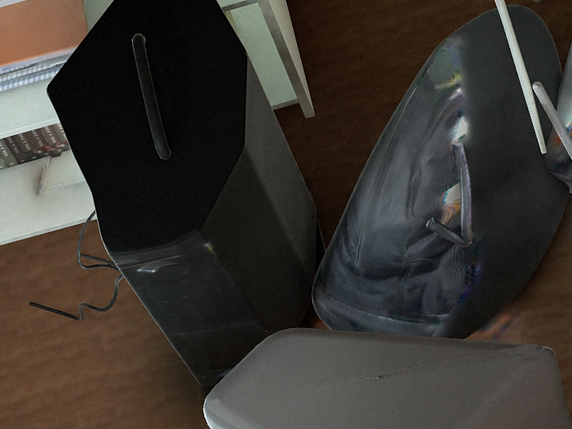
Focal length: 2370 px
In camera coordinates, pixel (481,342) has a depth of 3.06 m.
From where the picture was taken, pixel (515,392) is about 3.04 m away.
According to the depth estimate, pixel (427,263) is 3.61 m from the camera.
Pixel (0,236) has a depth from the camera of 3.92 m.
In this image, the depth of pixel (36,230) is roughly 3.91 m.
